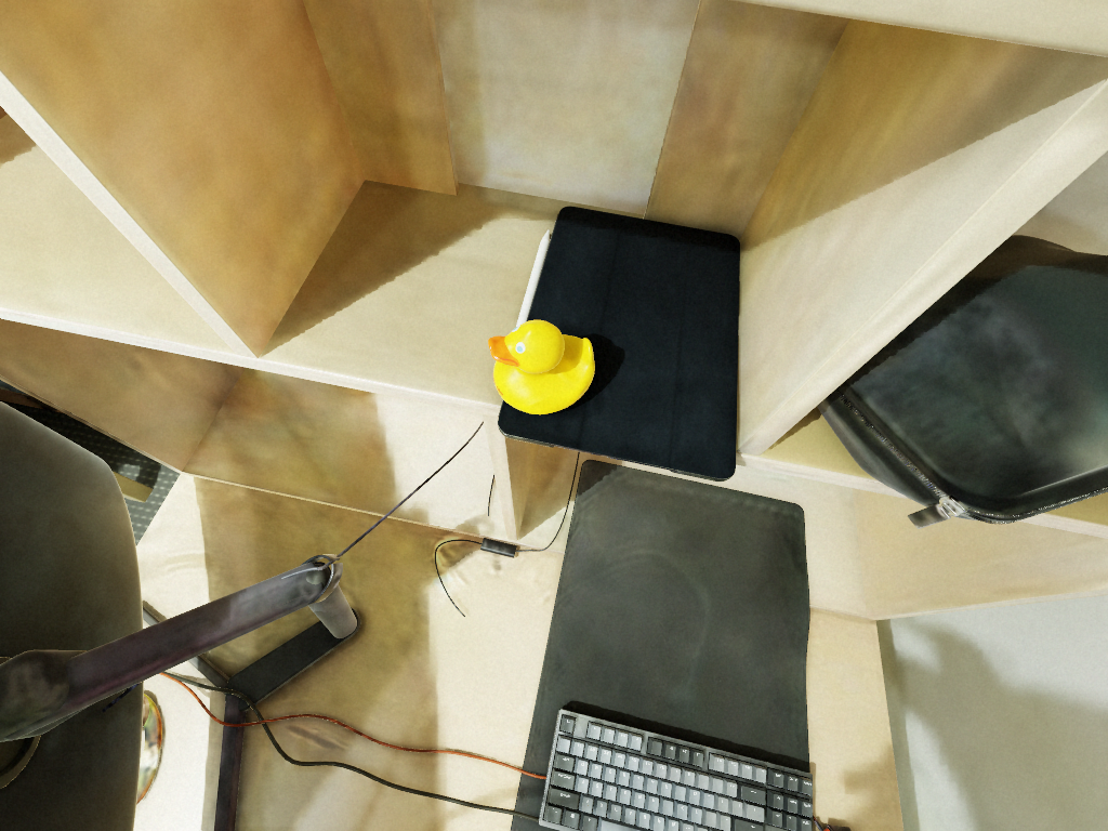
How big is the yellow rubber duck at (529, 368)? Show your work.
True size ~ 7.2 cm
Edges: (493, 373), (594, 359)
Size in pixels = sqrt((594 - 493)**2 + (373 - 359)**2) = 102 px
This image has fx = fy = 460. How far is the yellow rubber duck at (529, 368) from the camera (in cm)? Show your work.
Distance from the camera = focal length * true size / size in pixels = 460 * 7.2 / 102 = 32.5 cm
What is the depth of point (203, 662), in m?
0.67
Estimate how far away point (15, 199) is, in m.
0.43
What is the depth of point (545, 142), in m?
0.46
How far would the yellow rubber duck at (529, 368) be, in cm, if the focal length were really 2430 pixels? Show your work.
Distance from the camera = focal length * true size / size in pixels = 2430 * 7.2 / 102 = 171.5 cm
